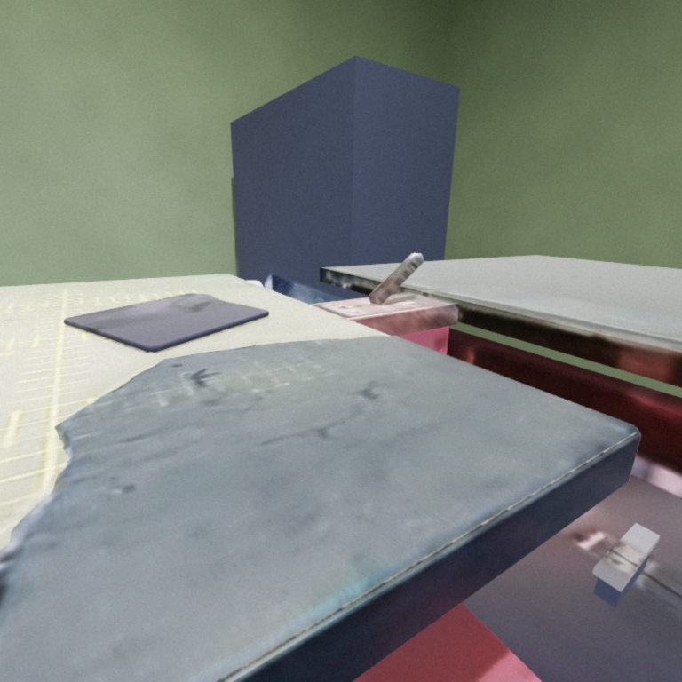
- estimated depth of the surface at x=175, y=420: 119 mm
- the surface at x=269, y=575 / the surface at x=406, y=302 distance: 267 mm
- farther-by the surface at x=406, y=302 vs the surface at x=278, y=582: 250 mm
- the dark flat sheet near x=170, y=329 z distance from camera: 209 mm
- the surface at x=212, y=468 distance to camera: 97 mm
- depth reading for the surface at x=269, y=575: 68 mm
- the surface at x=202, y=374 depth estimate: 155 mm
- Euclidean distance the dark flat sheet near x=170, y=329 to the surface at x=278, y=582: 169 mm
